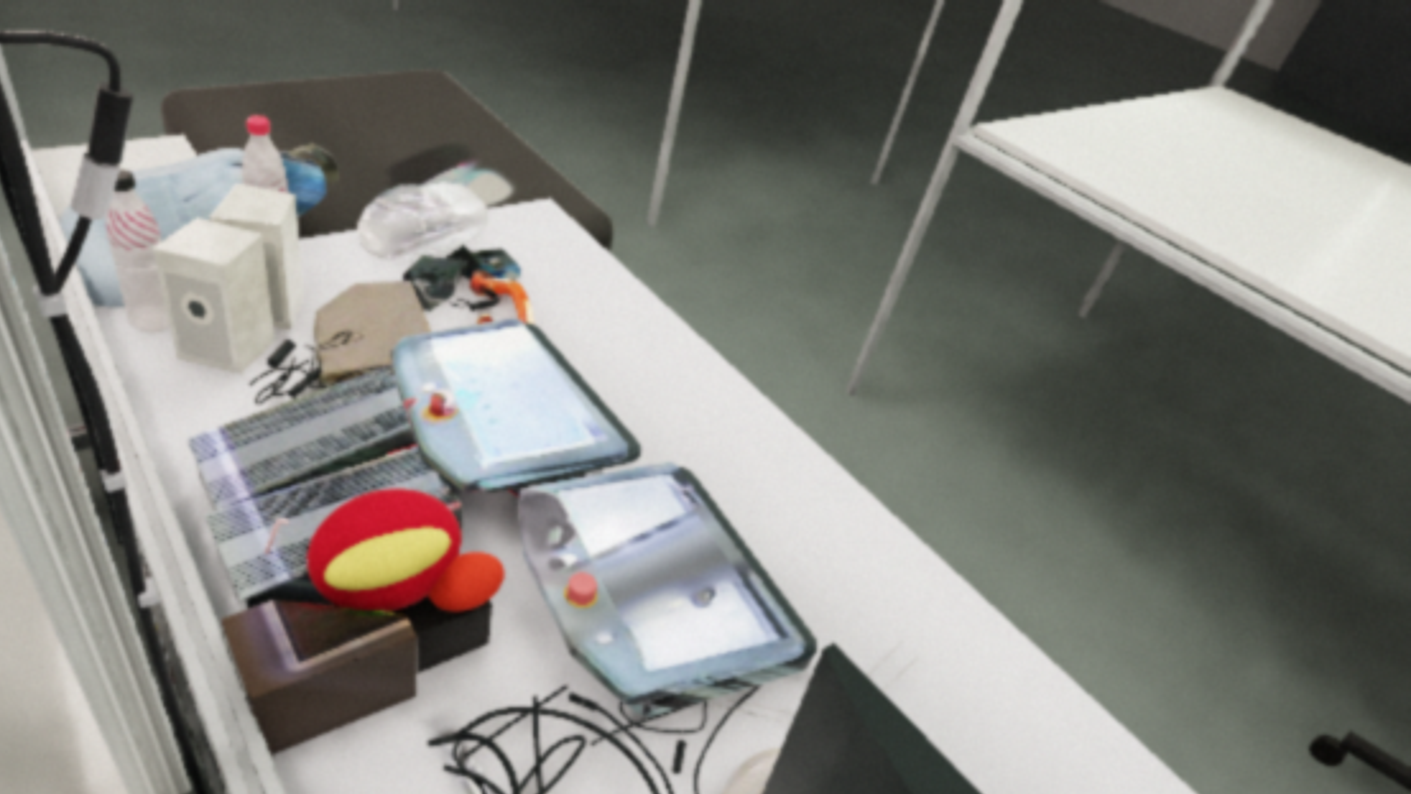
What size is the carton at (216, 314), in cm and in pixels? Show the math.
Real size ≈ 19.4 cm
Opposite edges: (204, 219), (223, 370)
Apparent size = sqrt((223 - 204)^2 + (370 - 219)^2) = 152 px
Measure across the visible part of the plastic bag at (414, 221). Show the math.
Real size ≈ 22.7 cm
Opposite edges: (357, 225), (487, 217)
Apparent size = sqrt((487 - 357)^2 + (225 - 217)^2) = 130 px
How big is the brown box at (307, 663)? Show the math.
Real size ≈ 15.2 cm
Opposite edges: (242, 688), (410, 625)
Apparent size = sqrt((410 - 242)^2 + (688 - 625)^2) = 179 px
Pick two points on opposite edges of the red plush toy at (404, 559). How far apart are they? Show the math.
Real size ≈ 11.3 cm
Opposite edges: (403, 487), (406, 607)
Apparent size = sqrt((406 - 403)^2 + (607 - 487)^2) = 120 px
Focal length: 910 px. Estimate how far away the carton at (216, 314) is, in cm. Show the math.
Depth = focal length * real size / apparent size = 910 * 19.4 / 152 = 116.1 cm
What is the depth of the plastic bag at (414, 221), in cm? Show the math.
Depth = focal length * real size / apparent size = 910 * 22.7 / 130 = 158.9 cm
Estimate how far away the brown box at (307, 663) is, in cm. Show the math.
Depth = focal length * real size / apparent size = 910 * 15.2 / 179 = 77.3 cm
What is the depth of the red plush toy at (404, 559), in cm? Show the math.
Depth = focal length * real size / apparent size = 910 * 11.3 / 120 = 85.7 cm
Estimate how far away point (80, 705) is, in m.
0.75
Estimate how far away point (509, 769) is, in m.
0.82
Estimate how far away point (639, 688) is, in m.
0.88
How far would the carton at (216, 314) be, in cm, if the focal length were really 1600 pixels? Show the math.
Depth = focal length * real size / apparent size = 1600 * 19.4 / 152 = 204.2 cm
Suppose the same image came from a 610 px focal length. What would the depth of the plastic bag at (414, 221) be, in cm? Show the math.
Depth = focal length * real size / apparent size = 610 * 22.7 / 130 = 106.5 cm
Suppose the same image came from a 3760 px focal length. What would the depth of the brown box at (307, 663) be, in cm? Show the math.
Depth = focal length * real size / apparent size = 3760 * 15.2 / 179 = 319.3 cm
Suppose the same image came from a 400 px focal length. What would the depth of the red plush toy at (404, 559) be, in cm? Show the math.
Depth = focal length * real size / apparent size = 400 * 11.3 / 120 = 37.7 cm
